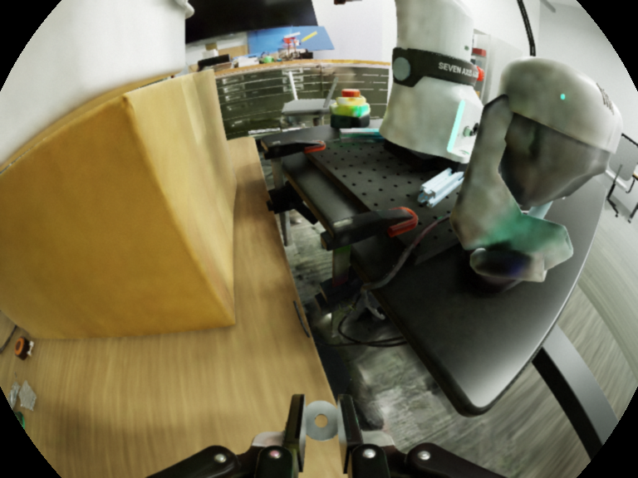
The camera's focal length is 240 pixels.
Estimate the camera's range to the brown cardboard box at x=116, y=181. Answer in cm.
~12.2 cm
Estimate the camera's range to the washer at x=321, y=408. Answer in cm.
~10.8 cm
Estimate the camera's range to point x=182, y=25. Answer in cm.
~18.5 cm
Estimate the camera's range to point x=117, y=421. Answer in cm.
~15.3 cm
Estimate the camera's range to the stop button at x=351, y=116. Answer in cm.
~49.5 cm
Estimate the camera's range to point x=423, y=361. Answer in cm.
~16.4 cm
